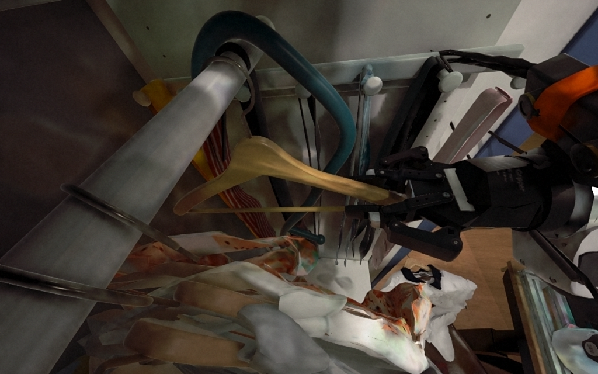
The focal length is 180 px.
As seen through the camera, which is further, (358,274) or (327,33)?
(358,274)

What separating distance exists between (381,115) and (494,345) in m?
1.282

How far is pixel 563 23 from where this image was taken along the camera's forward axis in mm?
228

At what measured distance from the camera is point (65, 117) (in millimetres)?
241

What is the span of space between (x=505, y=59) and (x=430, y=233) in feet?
0.560

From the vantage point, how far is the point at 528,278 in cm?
76.6

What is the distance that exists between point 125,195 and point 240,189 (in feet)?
1.121

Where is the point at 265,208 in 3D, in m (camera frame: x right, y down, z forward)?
(-0.056, 0.036, 0.302)

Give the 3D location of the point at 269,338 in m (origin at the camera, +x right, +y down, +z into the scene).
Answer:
(-0.016, 0.082, 0.099)

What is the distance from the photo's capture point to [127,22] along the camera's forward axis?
0.239 m

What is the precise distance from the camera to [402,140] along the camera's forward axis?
289 millimetres

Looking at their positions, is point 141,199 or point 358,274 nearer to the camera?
point 141,199

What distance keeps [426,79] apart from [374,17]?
0.311ft

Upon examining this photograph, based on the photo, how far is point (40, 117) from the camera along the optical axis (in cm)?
22.0

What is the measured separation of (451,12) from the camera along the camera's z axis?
201 mm

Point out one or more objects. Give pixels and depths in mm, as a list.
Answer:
- curved teal tube [204,44]: 172 mm
- pink tie [470,137]: 258 mm
- empty wooden hanger [278,162]: 203 mm
- blue tie [362,162]: 336 mm
- white floral shirt [199,293]: 104 mm

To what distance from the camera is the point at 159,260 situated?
16.9 cm

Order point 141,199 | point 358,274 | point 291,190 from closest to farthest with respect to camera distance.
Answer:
point 141,199 < point 291,190 < point 358,274
